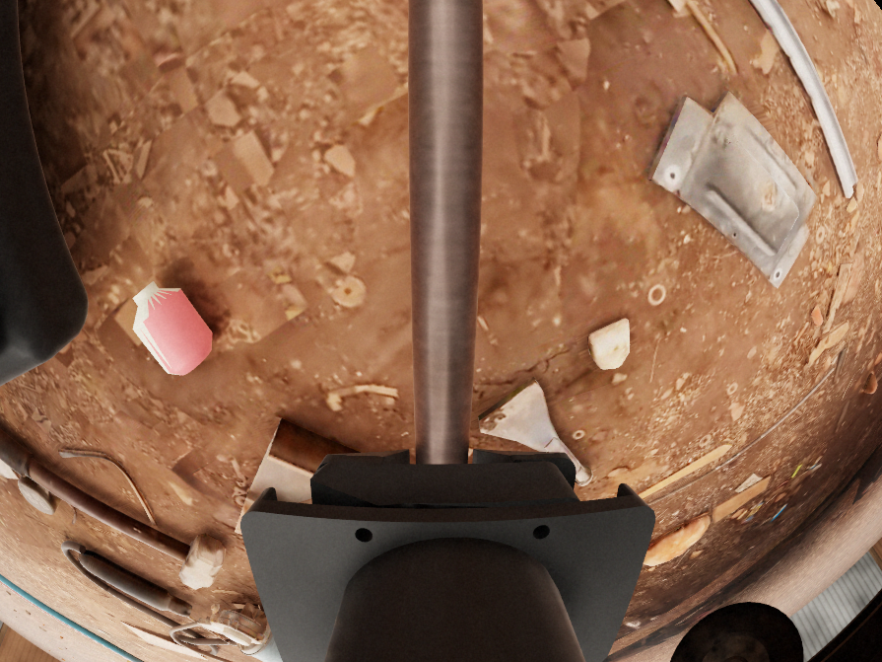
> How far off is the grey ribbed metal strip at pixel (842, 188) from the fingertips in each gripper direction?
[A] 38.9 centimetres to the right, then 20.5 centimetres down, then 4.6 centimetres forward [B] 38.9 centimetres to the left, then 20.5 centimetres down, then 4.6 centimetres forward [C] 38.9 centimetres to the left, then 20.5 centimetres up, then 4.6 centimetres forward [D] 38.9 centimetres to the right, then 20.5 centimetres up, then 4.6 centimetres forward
D
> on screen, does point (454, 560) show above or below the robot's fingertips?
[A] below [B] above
A
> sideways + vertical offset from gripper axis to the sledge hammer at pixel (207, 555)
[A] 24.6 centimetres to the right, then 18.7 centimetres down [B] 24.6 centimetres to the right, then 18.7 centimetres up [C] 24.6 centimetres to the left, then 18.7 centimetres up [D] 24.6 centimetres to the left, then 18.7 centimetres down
D
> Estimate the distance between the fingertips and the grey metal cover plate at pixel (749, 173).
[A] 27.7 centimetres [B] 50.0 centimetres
A
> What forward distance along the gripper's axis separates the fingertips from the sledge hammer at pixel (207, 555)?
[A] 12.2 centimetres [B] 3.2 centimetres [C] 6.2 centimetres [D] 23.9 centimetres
A
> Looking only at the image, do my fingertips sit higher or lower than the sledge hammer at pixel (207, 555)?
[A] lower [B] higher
B
